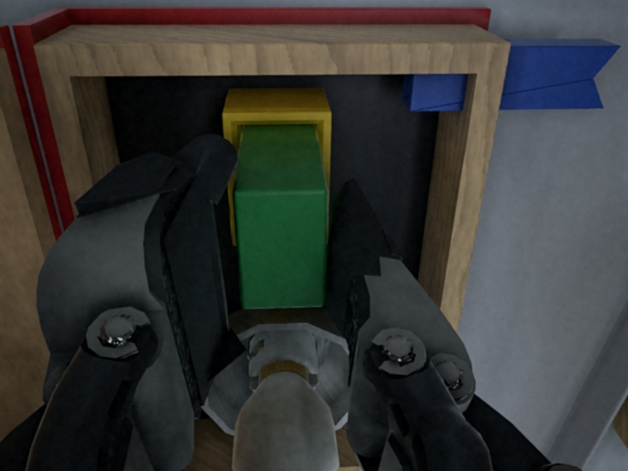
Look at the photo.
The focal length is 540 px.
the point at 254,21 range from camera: 145 millimetres
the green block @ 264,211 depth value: 108 millimetres
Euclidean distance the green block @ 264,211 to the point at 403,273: 31 millimetres
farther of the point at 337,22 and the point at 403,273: the point at 337,22
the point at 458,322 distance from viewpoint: 168 millimetres
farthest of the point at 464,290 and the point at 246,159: the point at 464,290
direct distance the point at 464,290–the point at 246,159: 81 millimetres
